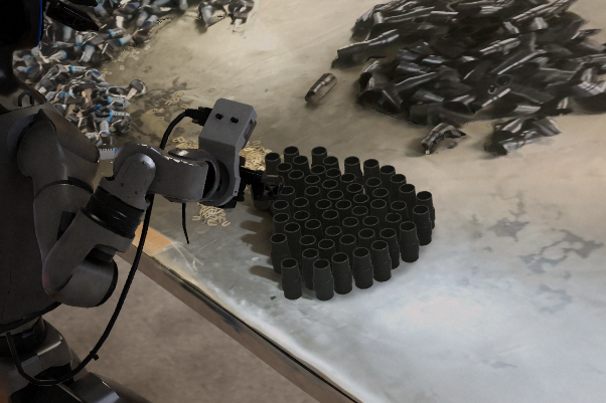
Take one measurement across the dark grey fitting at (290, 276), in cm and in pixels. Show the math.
Real span ≈ 5.3 cm
Endpoints: (288, 258), (293, 299)
Span in the image = √((293 - 288)² + (299 - 258)²) = 41 px
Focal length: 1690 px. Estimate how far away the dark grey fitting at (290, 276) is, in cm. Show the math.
Distance = focal length · real span / span in the image = 1690 · 5.3 / 41 = 218.5 cm
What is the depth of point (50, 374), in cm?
224.4
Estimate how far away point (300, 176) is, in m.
2.234
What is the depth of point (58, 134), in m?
1.964
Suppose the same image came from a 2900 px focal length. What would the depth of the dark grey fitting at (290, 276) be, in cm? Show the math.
Distance = focal length · real span / span in the image = 2900 · 5.3 / 41 = 374.9 cm
